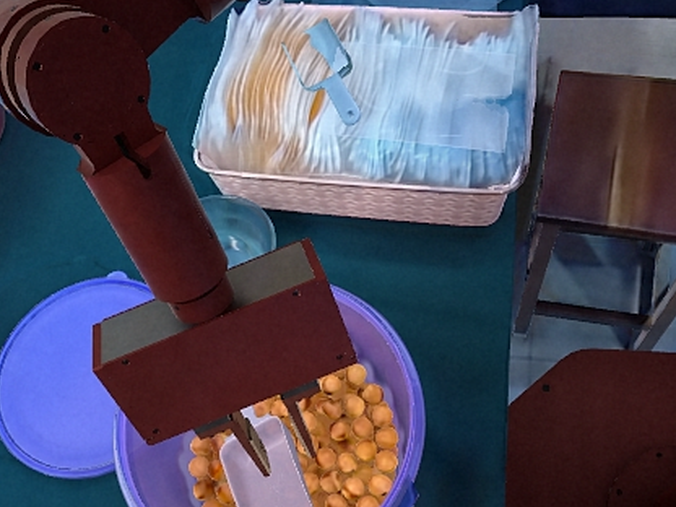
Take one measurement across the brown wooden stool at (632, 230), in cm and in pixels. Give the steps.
Actual size ≈ 44.2 cm
Edge pixels: (622, 326), (650, 76)
Size in the image = √((650 − 622)² + (326 − 76)²) = 252 px
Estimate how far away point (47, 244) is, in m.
0.794
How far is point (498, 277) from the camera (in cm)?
69.2
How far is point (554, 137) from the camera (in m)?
1.119
